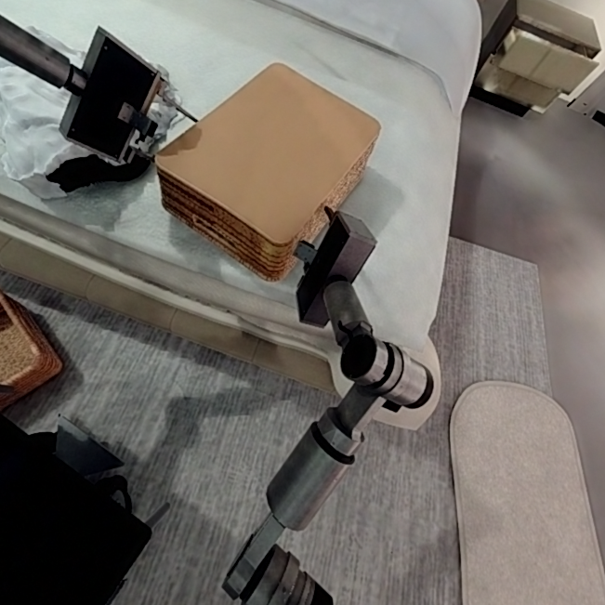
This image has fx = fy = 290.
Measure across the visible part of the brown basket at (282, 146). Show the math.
Actual span ≈ 40.2 cm
Opposite edges: (204, 236), (320, 85)
Apparent span = √((320 − 204)² + (236 − 85)²) = 190 px
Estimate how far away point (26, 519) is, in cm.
46.7
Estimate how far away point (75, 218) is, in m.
0.619
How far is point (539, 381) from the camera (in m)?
1.120
